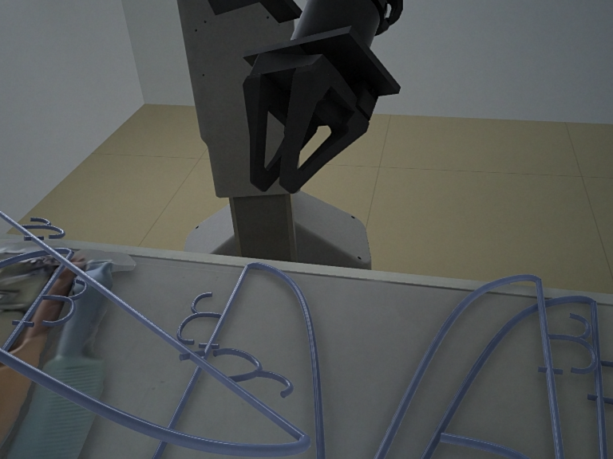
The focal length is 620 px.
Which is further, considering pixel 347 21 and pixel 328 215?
pixel 328 215

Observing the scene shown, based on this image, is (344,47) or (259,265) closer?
(344,47)

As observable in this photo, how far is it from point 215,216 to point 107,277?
1139 millimetres

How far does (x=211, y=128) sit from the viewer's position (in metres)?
1.11

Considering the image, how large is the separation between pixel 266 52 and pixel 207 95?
65.5cm

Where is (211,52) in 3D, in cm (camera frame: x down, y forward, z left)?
(-29.5, 103.6, 15.9)

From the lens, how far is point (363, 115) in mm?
437

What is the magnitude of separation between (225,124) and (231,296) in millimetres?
667

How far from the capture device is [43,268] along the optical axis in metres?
0.53

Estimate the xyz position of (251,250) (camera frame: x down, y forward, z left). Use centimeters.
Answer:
(4.4, 129.5, 11.4)

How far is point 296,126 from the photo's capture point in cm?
40.6

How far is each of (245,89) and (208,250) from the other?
1120mm

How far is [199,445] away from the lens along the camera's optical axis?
0.867ft

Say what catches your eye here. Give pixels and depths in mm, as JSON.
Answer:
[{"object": "blue hanger", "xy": [127, 417], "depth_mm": 272}]

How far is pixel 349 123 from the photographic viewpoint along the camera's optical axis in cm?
43.0

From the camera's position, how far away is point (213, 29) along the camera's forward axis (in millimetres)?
1014

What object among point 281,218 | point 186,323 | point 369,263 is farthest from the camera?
point 369,263

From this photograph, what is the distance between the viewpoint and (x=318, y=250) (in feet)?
4.96
